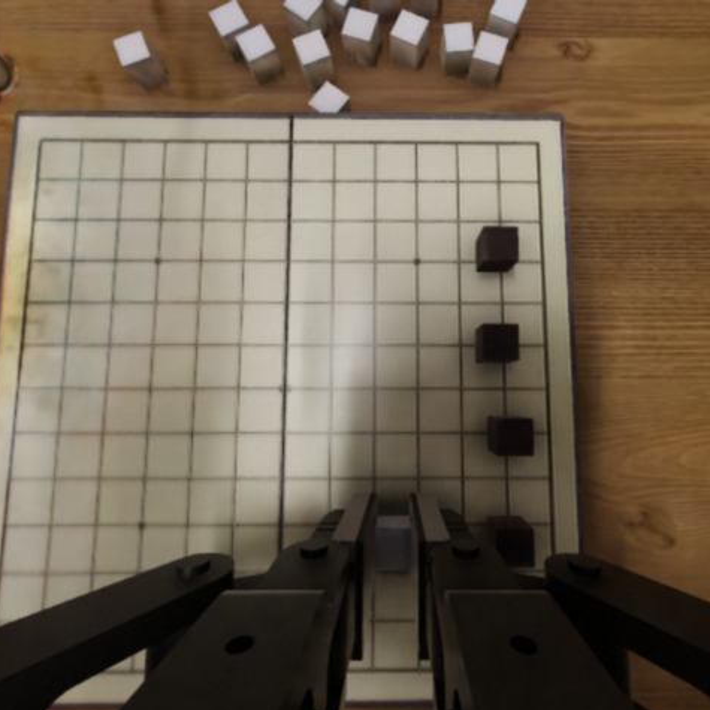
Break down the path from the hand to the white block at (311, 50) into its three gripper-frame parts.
30 millimeters left; 165 millimeters up; 16 millimeters forward
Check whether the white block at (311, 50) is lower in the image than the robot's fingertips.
no
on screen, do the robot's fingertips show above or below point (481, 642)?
above
